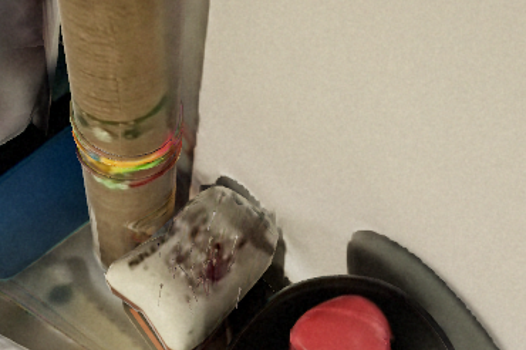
What's the minimum gripper opening that fits around the white pin cushion at [179, 261] (inches)? Use a full sentence.
Answer:
In reality, the white pin cushion at [179, 261] is 2.5 in wide.
Estimate the physical length of the white pin cushion at [179, 261] from the picture. I need it in inches. Use a full sentence.
Answer:
The longest visible dimension of the white pin cushion at [179, 261] is 3.6 in.
please estimate depth for the white pin cushion at [179, 261]
I need it in inches. Use a full sentence.
Answer:
The white pin cushion at [179, 261] lies at roughly 18.3 in from the camera.
